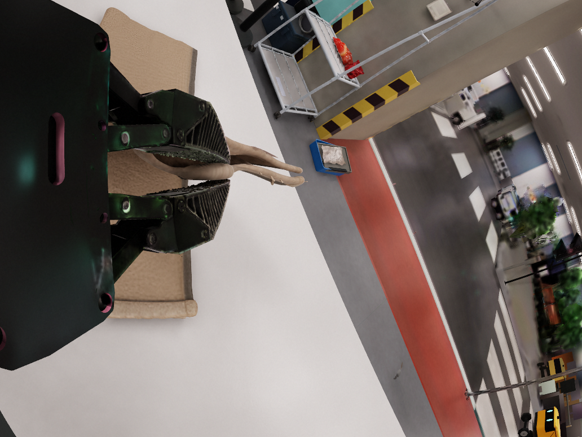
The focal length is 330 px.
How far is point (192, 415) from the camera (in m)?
0.257
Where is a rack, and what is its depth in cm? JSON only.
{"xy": [285, 84], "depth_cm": 206.5}
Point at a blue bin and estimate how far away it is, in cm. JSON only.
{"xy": [326, 154], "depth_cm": 213.7}
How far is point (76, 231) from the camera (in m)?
0.060
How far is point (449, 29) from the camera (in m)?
1.614
